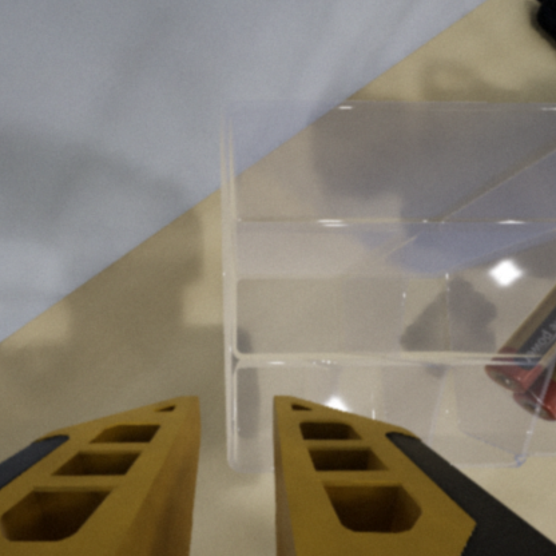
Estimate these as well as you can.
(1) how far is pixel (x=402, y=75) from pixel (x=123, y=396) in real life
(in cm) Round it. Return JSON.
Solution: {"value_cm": 23}
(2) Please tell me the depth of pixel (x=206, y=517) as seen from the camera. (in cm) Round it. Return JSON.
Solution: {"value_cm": 14}
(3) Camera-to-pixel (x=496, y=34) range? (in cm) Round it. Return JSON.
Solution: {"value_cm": 22}
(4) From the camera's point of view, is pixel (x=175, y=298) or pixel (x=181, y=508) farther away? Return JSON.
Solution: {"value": "pixel (x=175, y=298)"}
